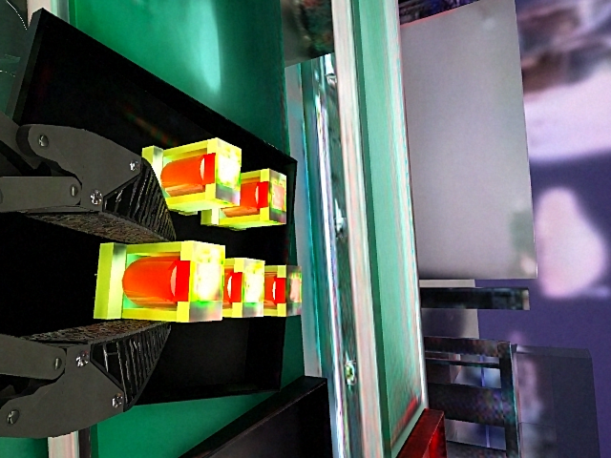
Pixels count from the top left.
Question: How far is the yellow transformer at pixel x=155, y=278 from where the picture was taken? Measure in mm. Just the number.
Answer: 166

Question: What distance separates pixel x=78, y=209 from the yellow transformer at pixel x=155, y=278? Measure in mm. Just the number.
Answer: 50

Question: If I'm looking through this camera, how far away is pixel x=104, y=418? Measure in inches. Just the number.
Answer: 5.0

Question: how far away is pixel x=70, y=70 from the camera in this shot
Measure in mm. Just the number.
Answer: 199

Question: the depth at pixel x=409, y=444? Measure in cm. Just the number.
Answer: 49.3

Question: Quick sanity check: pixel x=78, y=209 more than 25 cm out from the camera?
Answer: Nope

